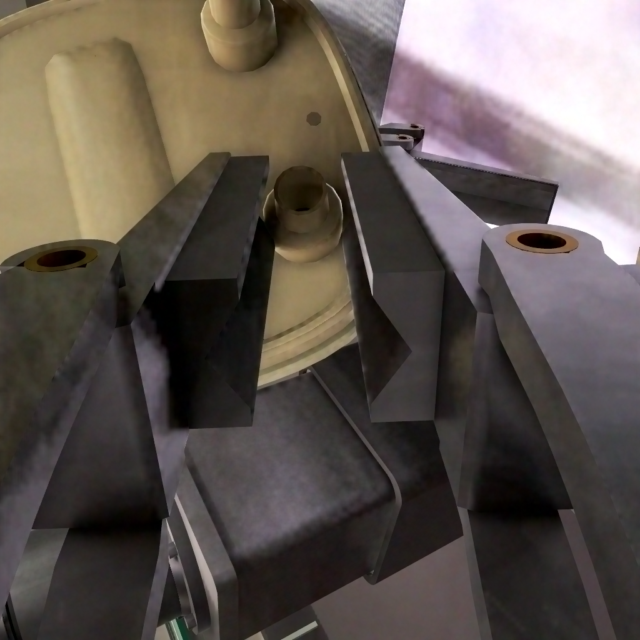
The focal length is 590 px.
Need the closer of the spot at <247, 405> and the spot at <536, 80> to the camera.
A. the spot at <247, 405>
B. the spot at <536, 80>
A

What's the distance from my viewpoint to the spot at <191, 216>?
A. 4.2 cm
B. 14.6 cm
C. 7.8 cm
C

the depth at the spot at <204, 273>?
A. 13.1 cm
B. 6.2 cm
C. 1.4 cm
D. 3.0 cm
B

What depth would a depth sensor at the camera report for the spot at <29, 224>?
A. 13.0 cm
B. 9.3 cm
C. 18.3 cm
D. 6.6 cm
A

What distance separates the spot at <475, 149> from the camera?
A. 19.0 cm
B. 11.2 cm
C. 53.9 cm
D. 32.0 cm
D

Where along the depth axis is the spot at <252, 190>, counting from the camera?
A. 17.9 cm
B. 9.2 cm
B

